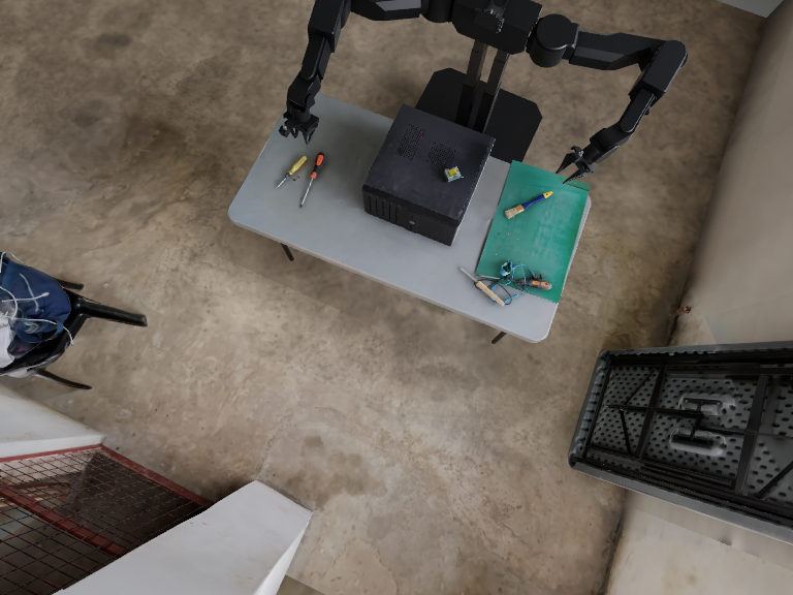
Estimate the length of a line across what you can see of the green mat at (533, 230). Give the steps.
Actual span ≈ 30.6 cm
Endpoints: (493, 218), (575, 244)
Span in pixels = sqrt((575 - 493)^2 + (244 - 218)^2) = 86 px
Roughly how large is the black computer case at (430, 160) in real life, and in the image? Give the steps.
Actual span ≈ 39.1 cm
Endpoints: (402, 227), (447, 120)
Span in pixels = sqrt((447 - 402)^2 + (227 - 120)^2) = 116 px
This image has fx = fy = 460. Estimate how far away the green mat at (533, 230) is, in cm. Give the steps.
Distance = focal length * actual span / span in pixels = 460 * 30.6 / 86 = 163.7 cm
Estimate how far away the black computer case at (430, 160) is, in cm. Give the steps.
Distance = focal length * actual span / span in pixels = 460 * 39.1 / 116 = 155.1 cm
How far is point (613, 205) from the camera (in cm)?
247.1
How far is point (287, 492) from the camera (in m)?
2.10
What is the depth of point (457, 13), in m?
1.49
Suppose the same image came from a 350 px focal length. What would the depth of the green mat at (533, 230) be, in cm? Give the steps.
Distance = focal length * actual span / span in pixels = 350 * 30.6 / 86 = 124.5 cm
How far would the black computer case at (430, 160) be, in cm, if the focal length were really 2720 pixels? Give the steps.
Distance = focal length * actual span / span in pixels = 2720 * 39.1 / 116 = 916.8 cm
